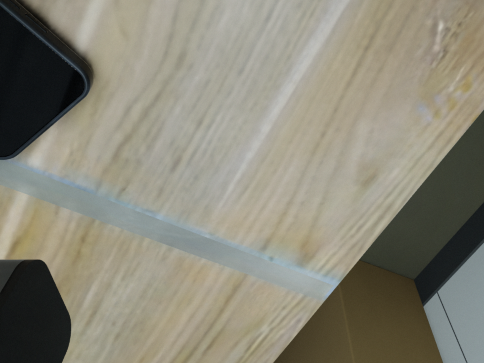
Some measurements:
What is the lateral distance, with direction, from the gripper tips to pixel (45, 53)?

left: 132 millimetres

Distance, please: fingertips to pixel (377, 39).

approx. 210 millimetres

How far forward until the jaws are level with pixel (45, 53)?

approx. 173 millimetres

